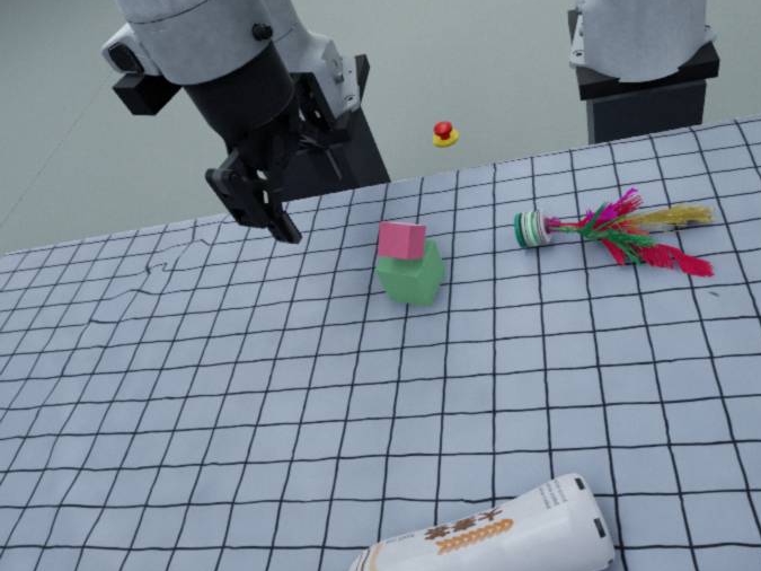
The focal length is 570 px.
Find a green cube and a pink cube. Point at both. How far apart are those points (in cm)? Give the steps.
Green cube: pixel (412, 280), depth: about 58.2 cm
Pink cube: pixel (412, 235), depth: about 55.8 cm
Offset in the image plane: about 4.4 cm
Depth offset = 58.2 - 55.8 = 2.4 cm
Total distance = sqrt(offset in the image plane^2 + depth offset^2) = sqrt(4.4^2 + 2.4^2) = 5.0 cm
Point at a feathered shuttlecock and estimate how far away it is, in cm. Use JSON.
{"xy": [616, 236], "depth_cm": 55.3}
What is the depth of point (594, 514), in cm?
38.3
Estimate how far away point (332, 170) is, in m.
0.55
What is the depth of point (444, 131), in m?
1.27
